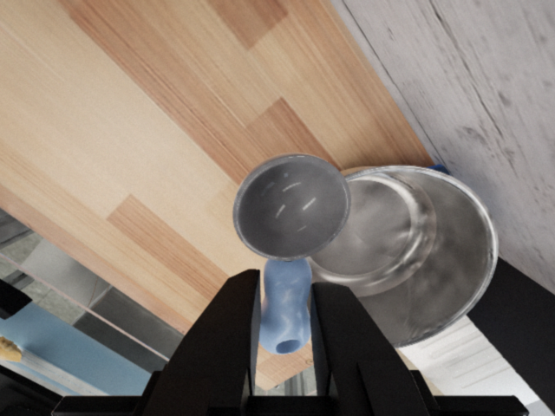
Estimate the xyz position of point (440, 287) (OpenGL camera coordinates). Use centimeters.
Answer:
(10.2, -5.0, -14.8)

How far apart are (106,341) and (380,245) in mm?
565

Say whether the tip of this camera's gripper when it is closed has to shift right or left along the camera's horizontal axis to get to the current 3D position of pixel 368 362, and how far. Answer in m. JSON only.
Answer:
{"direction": "right", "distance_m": 0.017}

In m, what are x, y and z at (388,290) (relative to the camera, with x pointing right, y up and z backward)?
(0.080, -0.060, -0.173)

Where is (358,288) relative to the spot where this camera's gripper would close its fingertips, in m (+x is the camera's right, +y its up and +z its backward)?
(0.059, -0.028, -0.090)

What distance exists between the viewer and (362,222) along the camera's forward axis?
6.55 inches

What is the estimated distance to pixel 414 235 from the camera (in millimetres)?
168

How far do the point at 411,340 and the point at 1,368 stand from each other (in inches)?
15.23

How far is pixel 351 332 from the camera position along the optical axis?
2.45 inches

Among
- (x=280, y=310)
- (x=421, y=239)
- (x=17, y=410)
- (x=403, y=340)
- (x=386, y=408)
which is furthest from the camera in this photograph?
(x=17, y=410)

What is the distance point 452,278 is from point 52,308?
4.105 feet

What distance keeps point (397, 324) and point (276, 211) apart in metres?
0.125

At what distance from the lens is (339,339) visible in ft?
0.197

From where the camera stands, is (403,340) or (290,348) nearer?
(290,348)

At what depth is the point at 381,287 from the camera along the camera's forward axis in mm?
177

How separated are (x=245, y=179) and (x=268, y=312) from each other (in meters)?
0.052

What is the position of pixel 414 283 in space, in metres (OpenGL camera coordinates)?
(0.094, -0.052, -0.163)

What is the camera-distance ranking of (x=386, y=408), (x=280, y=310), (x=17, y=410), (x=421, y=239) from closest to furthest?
1. (x=386, y=408)
2. (x=280, y=310)
3. (x=421, y=239)
4. (x=17, y=410)

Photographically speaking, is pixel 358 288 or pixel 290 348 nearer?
pixel 290 348

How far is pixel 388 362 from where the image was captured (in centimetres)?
5.2

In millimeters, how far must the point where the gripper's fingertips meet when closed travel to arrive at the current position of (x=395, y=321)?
106

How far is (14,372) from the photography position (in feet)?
0.834

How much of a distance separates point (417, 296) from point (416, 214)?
54 mm

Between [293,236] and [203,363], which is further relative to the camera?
[293,236]

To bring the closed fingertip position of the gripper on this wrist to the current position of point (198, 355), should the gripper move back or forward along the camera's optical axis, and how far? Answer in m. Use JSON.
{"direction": "back", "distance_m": 0.037}

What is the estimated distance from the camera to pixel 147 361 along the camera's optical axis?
501mm

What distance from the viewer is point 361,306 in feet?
0.233
